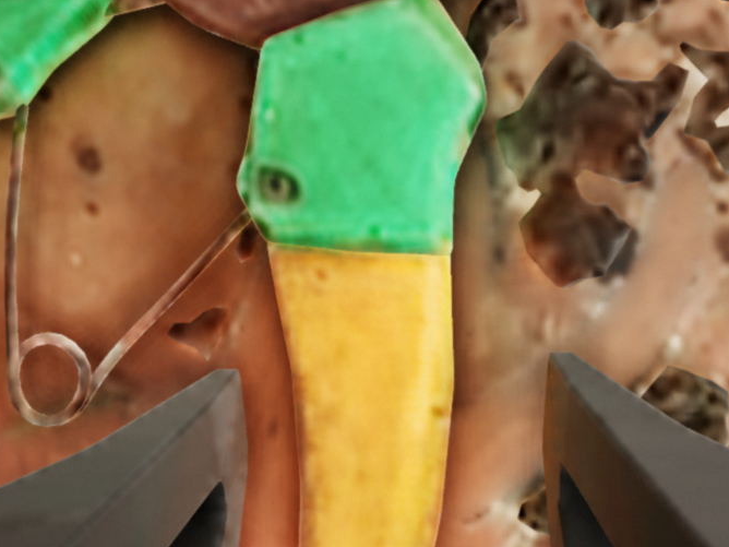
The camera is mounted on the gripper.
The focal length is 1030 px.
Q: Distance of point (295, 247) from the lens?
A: Roughly 0.121 m from the viewpoint.
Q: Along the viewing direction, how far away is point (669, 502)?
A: 0.069 m from the camera.
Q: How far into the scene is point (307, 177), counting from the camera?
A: 0.118 m or so.
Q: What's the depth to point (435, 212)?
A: About 0.118 m from the camera.
